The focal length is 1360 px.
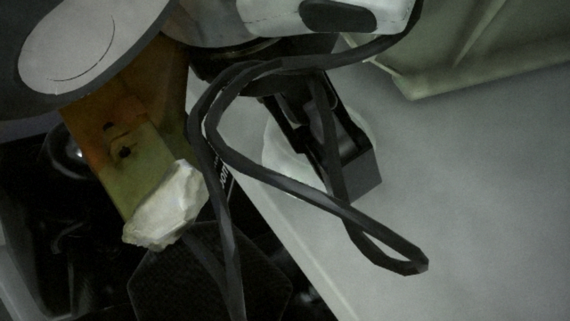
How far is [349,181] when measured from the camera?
0.647 m

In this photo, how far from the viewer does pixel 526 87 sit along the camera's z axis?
2.823ft

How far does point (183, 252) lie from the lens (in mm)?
953

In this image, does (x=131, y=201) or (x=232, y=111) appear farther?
(x=232, y=111)

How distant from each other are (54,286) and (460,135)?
44.8 centimetres

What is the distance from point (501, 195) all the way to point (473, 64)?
0.331 feet

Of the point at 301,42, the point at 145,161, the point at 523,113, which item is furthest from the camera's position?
the point at 523,113

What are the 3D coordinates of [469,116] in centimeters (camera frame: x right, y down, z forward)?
(11.3, -2.7, 83.1)

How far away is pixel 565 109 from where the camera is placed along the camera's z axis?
854mm

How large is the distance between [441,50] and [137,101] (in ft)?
1.010

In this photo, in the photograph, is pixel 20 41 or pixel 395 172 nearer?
pixel 20 41

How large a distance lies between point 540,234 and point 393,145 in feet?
0.325

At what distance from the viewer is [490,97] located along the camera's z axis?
0.847m

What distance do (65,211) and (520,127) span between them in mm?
408

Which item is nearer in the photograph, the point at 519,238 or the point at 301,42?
the point at 301,42

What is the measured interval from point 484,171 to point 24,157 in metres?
0.453

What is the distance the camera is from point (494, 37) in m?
0.850

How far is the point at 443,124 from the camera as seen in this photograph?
2.695ft

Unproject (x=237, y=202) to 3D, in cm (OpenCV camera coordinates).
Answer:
(-3.5, 3.1, 100.8)

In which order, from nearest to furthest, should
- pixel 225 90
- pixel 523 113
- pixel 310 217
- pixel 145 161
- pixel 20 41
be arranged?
pixel 20 41, pixel 225 90, pixel 145 161, pixel 310 217, pixel 523 113

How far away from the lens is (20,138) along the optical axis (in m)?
1.129

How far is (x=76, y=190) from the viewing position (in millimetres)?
1071

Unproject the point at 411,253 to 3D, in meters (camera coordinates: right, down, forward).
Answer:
(0.043, 0.032, 0.466)
